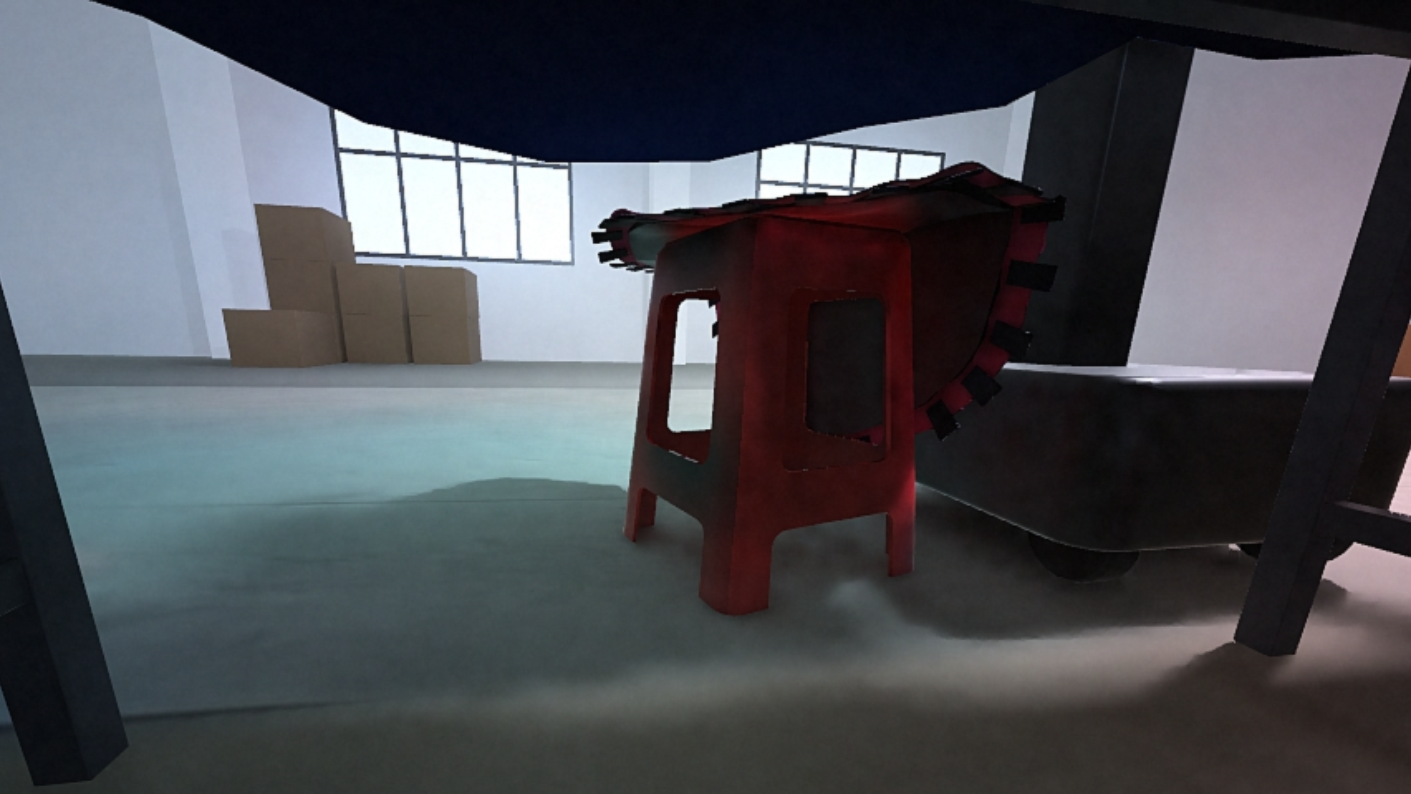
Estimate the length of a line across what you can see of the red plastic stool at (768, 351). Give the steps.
Physical size ≈ 47.4 cm
Endpoints: (768, 214), (768, 589)
Size in the image = 589 - 214 = 375 px
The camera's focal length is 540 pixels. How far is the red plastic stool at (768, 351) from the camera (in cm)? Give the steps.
Depth = focal length * physical size / size in the image = 540 * 47.4 / 375 = 68.3 cm
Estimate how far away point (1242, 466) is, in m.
0.728
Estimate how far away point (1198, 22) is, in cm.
47.5
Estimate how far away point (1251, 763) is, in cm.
48.5
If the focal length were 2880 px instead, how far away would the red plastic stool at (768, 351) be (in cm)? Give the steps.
Depth = focal length * physical size / size in the image = 2880 * 47.4 / 375 = 364.0 cm
